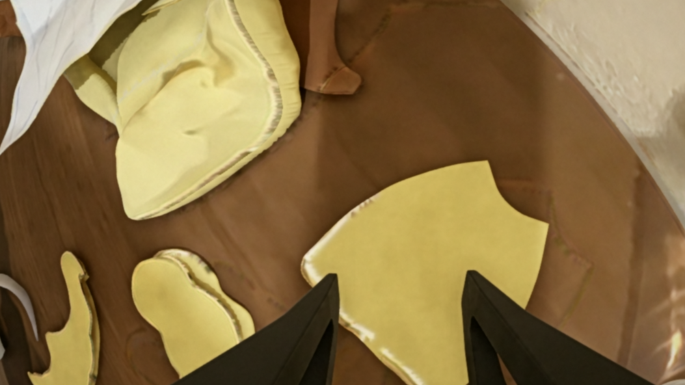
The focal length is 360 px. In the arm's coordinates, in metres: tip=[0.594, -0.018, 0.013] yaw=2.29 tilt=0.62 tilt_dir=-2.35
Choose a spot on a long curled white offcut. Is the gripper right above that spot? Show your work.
Long curled white offcut: at (16, 289)
Spot straight below the gripper: (403, 274)
Error right in the picture: about -0.296 m
Error up in the picture: about -0.039 m
Picture right, in the arm's axes = (cos(yaw), sin(yaw)) = (cos(2.29), sin(2.29)) = (-0.659, 0.752)
Picture up, in the arm's axes = (-sin(yaw), cos(yaw)) = (-0.752, -0.659)
Move = error right * picture right + error up * picture up = -0.296 * (-0.659, 0.752) + (-0.039) * (-0.752, -0.659) = (0.224, -0.197) m
Target = tip + move = (0.594, -0.018) + (0.224, -0.197) = (0.818, -0.215) m
Length of the move = sqrt(0.224^2 + (-0.197)^2) = 0.298 m
Lined up (within 0.02 m)? 0.298 >= 0.02, so no
